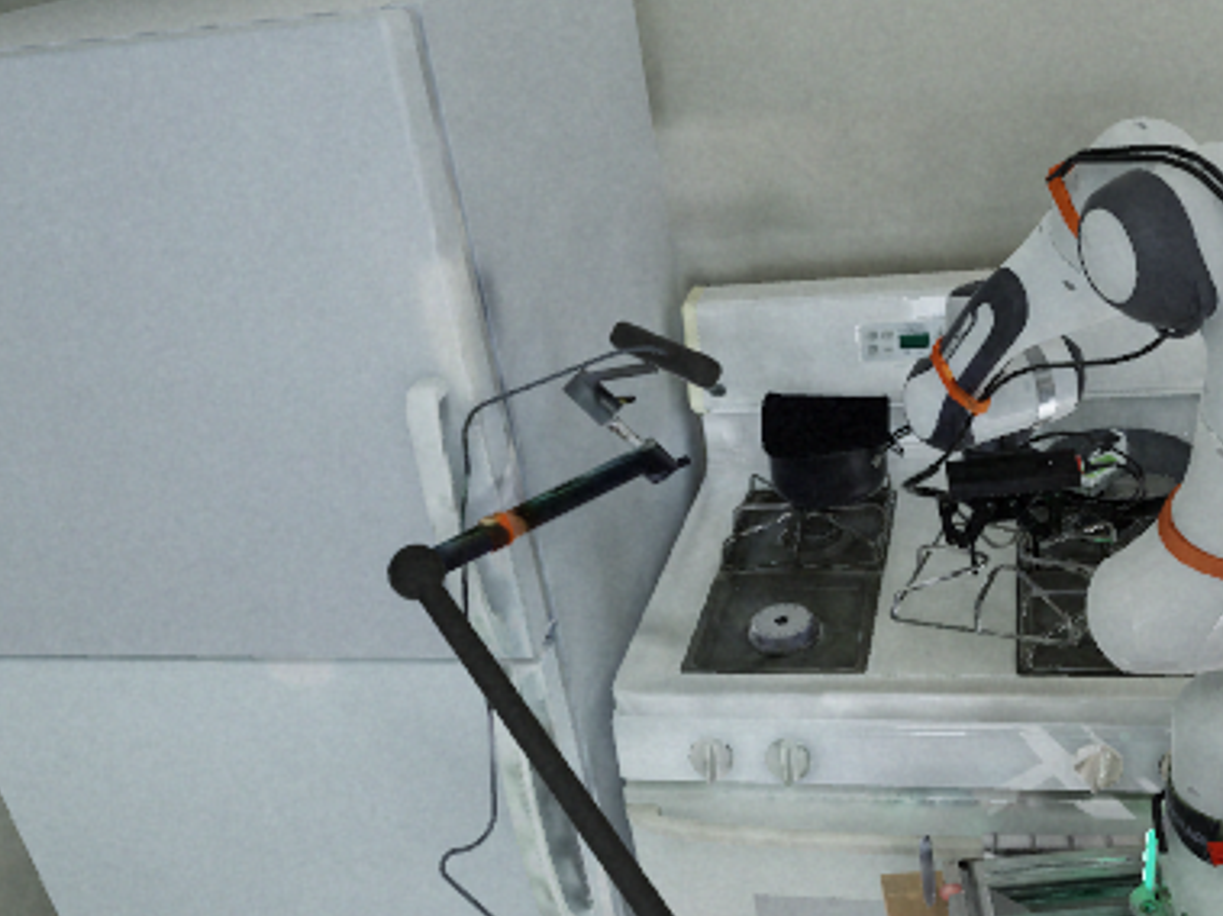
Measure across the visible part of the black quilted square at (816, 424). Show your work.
Physical size ≈ 17.6 cm
Opposite edges: (761, 424), (889, 424)
Size in pixels = 889 − 761 = 128 px
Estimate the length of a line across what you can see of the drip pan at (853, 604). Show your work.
Physical size ≈ 22.3 cm
Opposite edges: (697, 622), (874, 622)
Size in pixels = 874 − 697 = 177 px
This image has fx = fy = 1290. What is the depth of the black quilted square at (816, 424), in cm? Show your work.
Distance = focal length × physical size ÷ size in pixels = 1290 × 17.6 ÷ 128 = 177.4 cm
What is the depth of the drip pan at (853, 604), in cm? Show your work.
Distance = focal length × physical size ÷ size in pixels = 1290 × 22.3 ÷ 177 = 162.5 cm
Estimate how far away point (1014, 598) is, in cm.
158.7
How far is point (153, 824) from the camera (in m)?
1.593
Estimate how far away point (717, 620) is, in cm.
164.6
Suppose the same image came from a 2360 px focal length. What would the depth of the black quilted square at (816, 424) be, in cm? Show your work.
Distance = focal length × physical size ÷ size in pixels = 2360 × 17.6 ÷ 128 = 324.5 cm
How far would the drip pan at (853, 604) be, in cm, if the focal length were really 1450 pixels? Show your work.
Distance = focal length × physical size ÷ size in pixels = 1450 × 22.3 ÷ 177 = 182.7 cm
